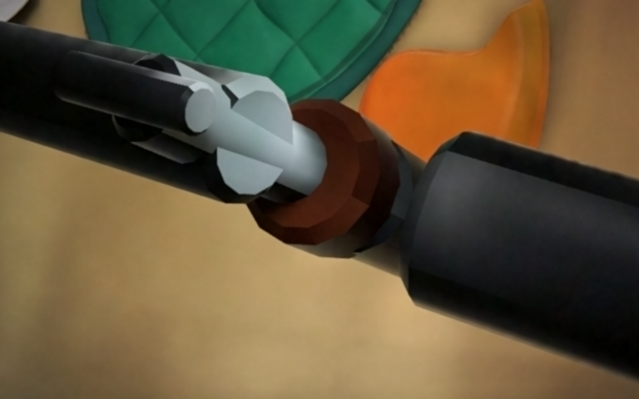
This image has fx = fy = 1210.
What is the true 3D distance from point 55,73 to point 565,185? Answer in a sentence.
Measured in 3D, the distance from point 55,73 to point 565,185 is 9.1 cm.
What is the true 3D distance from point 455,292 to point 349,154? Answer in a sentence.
Measured in 3D, the distance from point 455,292 to point 349,154 is 3.3 cm.
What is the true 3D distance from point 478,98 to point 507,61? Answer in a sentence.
Measured in 3D, the distance from point 478,98 to point 507,61 is 1.9 cm.
